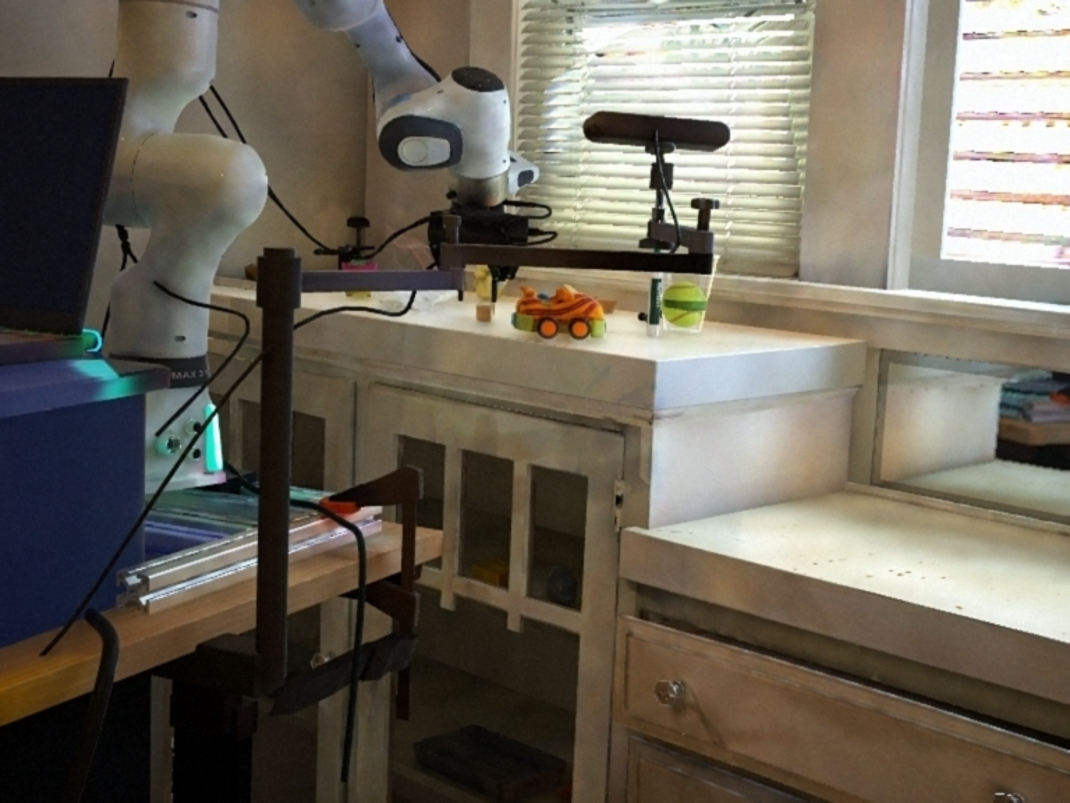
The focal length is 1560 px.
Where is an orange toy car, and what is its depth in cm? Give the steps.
Pixel: (560, 317)
Opposite edges: (515, 309), (603, 313)
Size in the image = √((603 − 515)² + (313 − 309)²) = 88 px
Physical size ≈ 11.7 cm
Distance from the camera = focal length × physical size ÷ size in the image = 1560 × 11.7 ÷ 88 = 207.4 cm
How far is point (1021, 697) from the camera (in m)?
1.610
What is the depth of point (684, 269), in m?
1.524
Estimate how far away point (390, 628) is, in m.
2.329
